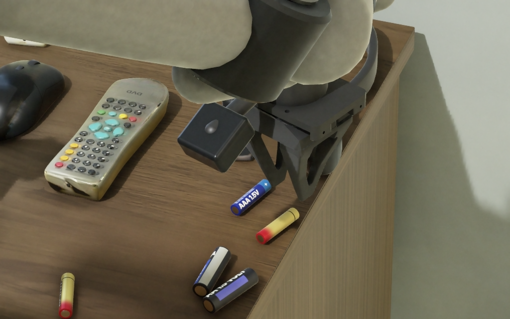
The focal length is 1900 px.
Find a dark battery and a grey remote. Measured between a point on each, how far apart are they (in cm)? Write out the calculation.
Dark battery: pixel (233, 290), depth ≈ 145.8 cm
Grey remote: pixel (70, 170), depth ≈ 156.6 cm
Difference in the image plane ≈ 16.4 cm
Depth difference = 156.6 − 145.8 = 10.8 cm
Distance = √(difference in the image plane² + depth difference²) = √(16.4² + 10.8²) = 19.6 cm
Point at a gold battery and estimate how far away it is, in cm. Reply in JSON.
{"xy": [275, 225], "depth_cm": 152.6}
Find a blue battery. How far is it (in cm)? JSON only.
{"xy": [250, 200], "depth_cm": 155.6}
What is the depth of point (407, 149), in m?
1.887
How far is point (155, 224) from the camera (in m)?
1.546
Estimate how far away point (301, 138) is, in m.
1.442
